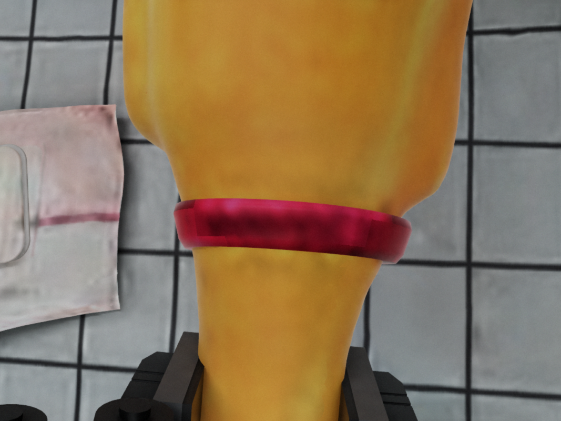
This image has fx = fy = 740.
Find the distance between the surface at (153, 36) and the camera.
(A) 0.13 metres (B) 0.30 metres (C) 0.20 metres (D) 0.09 metres

A

The surface at (10, 227) and the surface at (390, 72): which is further from the camera?
(A) the surface at (10, 227) (B) the surface at (390, 72)

A

The surface at (435, 82) — depth?
(A) 0.14 metres (B) 0.08 metres

A

I'd like the distance from the camera to the surface at (333, 113).
(A) 0.23 metres (B) 0.43 metres (C) 0.06 metres (D) 0.12 metres

D

What distance is the surface at (373, 205) from the camera at?
(A) 0.13 metres (B) 0.03 metres (C) 0.06 metres

A

Give me the range from the camera to the surface at (221, 177).
(A) 0.13 metres (B) 0.22 metres

A

I'm wondering how far the surface at (221, 177) is from the surface at (333, 113).
(A) 0.01 metres (B) 0.02 metres

B

